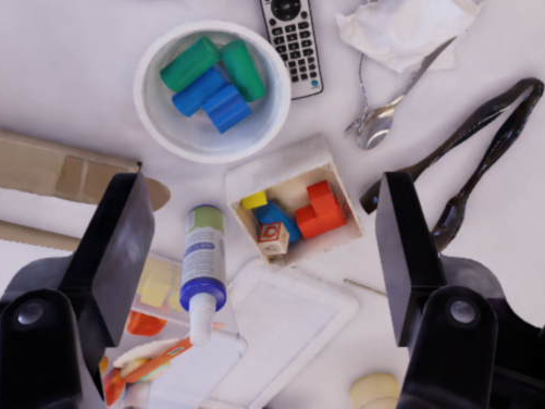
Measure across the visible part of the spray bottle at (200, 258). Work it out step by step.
Real size ≈ 4.9 cm
Edge pixels: (182, 258), (225, 258)
Size in the image = 225 - 182 = 43 px
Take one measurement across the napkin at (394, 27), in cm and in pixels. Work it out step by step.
Real size ≈ 13.3 cm
Edge pixels: (339, 31), (473, 23)
Size in the image = sqrt((473 - 339)^2 + (31 - 23)^2) = 134 px
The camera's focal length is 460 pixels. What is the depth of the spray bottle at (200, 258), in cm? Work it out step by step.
Depth = focal length * real size / size in the image = 460 * 4.9 / 43 = 52.4 cm
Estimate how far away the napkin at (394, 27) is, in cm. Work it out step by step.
Depth = focal length * real size / size in the image = 460 * 13.3 / 134 = 45.7 cm
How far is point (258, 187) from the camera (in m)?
0.530
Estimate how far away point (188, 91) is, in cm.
48.7
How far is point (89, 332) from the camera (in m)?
0.092
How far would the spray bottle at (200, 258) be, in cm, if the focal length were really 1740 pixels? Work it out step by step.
Depth = focal length * real size / size in the image = 1740 * 4.9 / 43 = 198.3 cm
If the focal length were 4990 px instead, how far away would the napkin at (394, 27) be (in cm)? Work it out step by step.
Depth = focal length * real size / size in the image = 4990 * 13.3 / 134 = 495.3 cm
